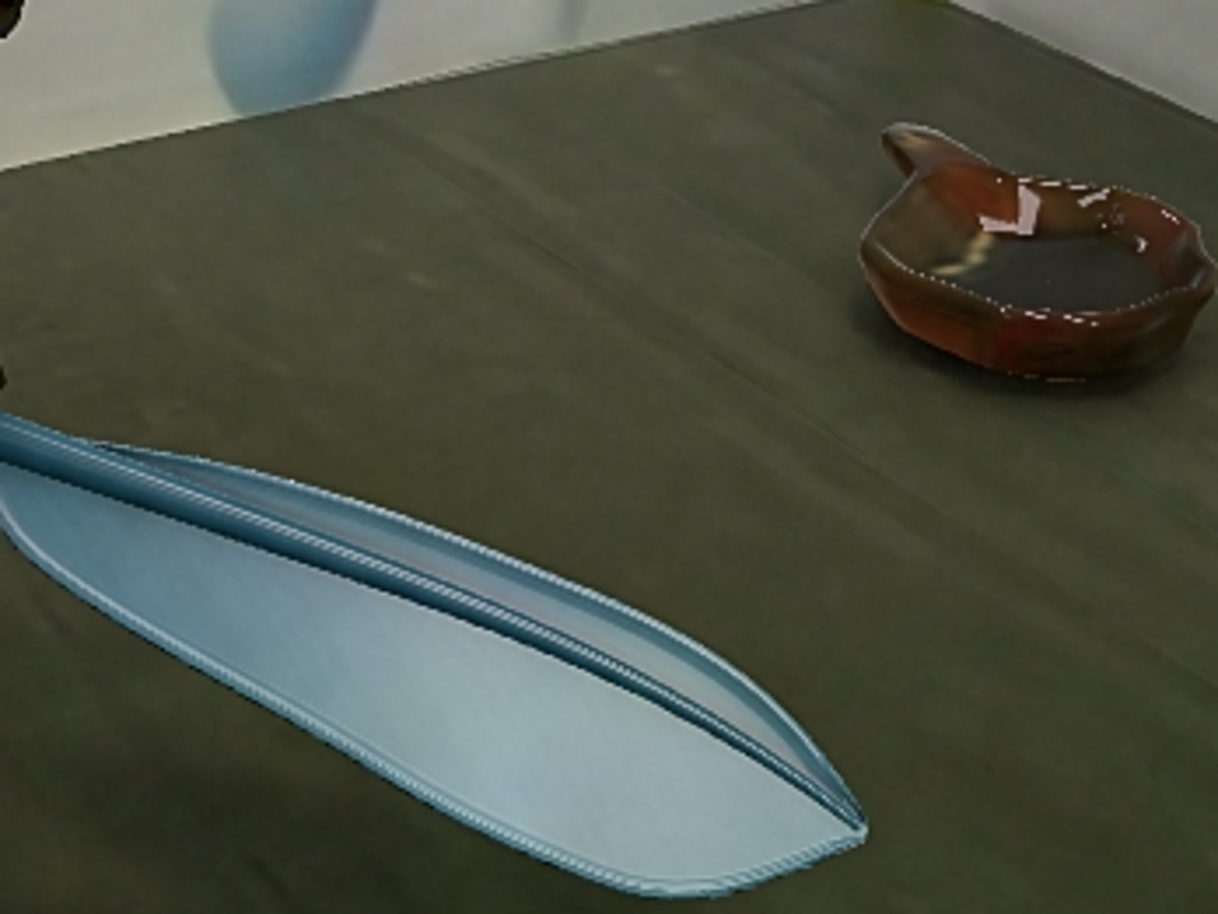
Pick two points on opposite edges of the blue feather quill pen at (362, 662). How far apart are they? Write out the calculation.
Real size ≈ 3.3 cm
Edge pixels: (323, 741), (431, 525)
Size in the image = √((431 - 323)² + (741 - 525)²) = 241 px
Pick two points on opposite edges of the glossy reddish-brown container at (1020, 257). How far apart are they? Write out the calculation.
Real size ≈ 7.3 cm
Edge pixels: (871, 221), (1196, 321)
Size in the image = √((1196 - 871)² + (321 - 221)²) = 340 px
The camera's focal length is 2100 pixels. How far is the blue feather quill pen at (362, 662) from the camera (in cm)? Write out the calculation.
Distance = focal length · real size / size in the image = 2100 · 3.3 / 241 = 28.8 cm
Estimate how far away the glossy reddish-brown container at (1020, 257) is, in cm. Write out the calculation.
Distance = focal length · real size / size in the image = 2100 · 7.3 / 340 = 45.1 cm
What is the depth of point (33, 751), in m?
0.342
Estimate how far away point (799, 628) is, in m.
0.374
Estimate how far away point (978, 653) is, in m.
0.369
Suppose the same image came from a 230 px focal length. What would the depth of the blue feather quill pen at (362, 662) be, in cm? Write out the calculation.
Distance = focal length · real size / size in the image = 230 · 3.3 / 241 = 3.1 cm
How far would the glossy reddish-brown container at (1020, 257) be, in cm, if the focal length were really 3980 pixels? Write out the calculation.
Distance = focal length · real size / size in the image = 3980 · 7.3 / 340 = 85.5 cm
